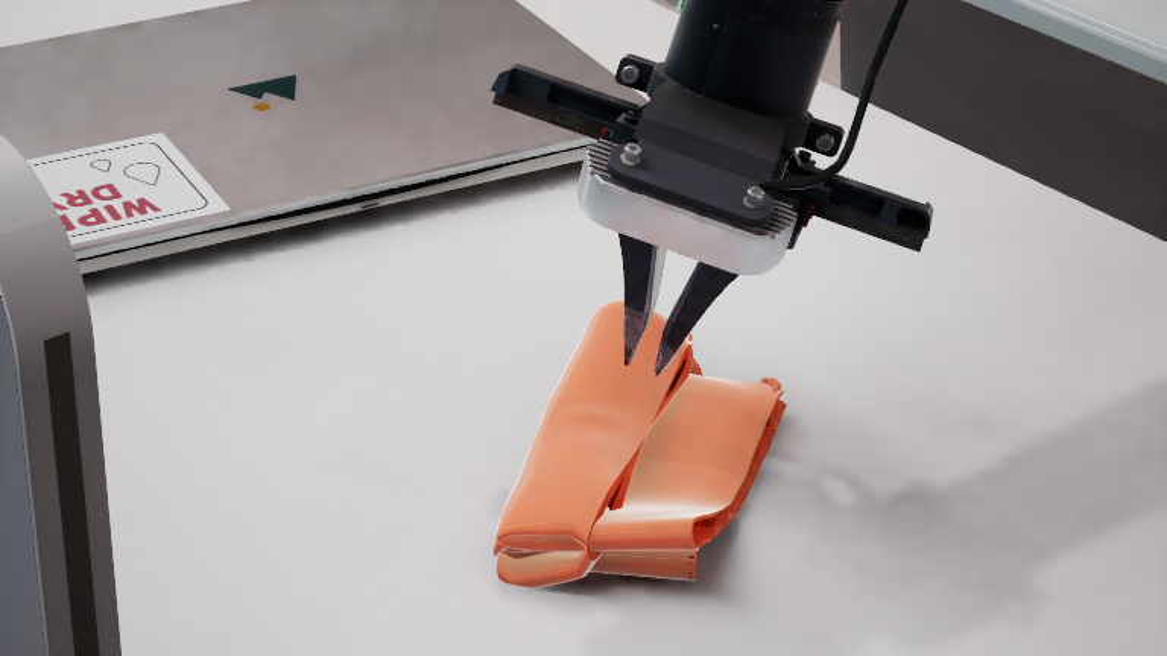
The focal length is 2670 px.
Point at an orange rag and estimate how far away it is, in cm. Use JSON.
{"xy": [649, 436], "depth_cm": 105.8}
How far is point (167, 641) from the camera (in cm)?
95.6
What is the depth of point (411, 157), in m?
1.25
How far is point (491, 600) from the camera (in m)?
0.98
